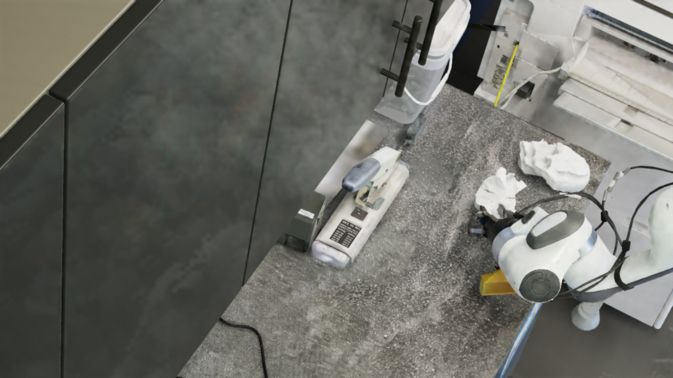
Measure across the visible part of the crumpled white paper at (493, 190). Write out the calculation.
Physical span ≈ 7.7 cm
Endpoints: (481, 184), (515, 201)
Span in the image = √((515 − 481)² + (201 − 184)²) = 38 px
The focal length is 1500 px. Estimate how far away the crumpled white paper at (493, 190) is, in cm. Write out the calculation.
Distance from the camera = focal length × physical span / span in the image = 1500 × 7.7 / 38 = 303.9 cm
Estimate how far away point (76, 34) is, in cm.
122.9
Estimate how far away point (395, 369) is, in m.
2.76
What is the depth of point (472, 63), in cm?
458.4
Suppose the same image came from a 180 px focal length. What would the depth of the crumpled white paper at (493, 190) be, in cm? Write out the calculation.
Distance from the camera = focal length × physical span / span in the image = 180 × 7.7 / 38 = 36.5 cm
